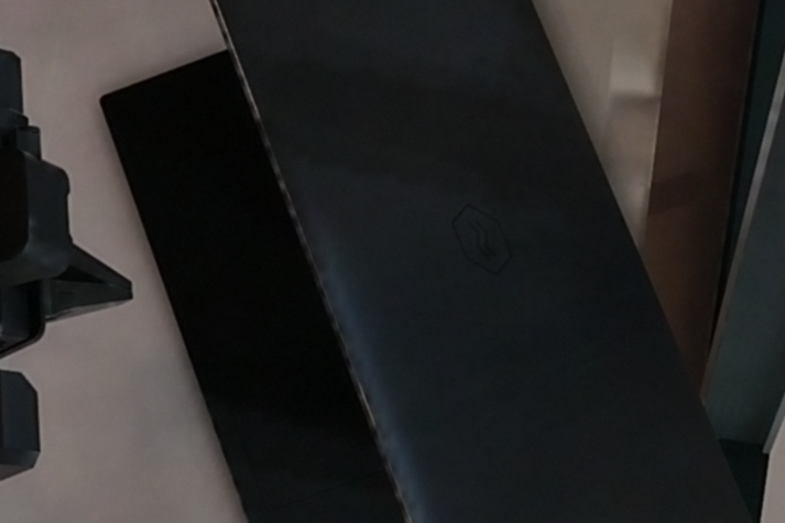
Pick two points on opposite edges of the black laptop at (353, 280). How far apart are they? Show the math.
Real size ≈ 24.8 cm
Edge pixels: (184, 341), (611, 189)
Size in pixels = √((611 - 184)² + (341 - 189)²) = 453 px
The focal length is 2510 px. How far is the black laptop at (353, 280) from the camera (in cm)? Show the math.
Distance from the camera = focal length · real size / size in pixels = 2510 · 24.8 / 453 = 137.4 cm
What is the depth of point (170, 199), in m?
1.418
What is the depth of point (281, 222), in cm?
140.3
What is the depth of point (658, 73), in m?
1.412
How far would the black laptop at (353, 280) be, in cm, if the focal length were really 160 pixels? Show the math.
Distance from the camera = focal length · real size / size in pixels = 160 · 24.8 / 453 = 8.8 cm
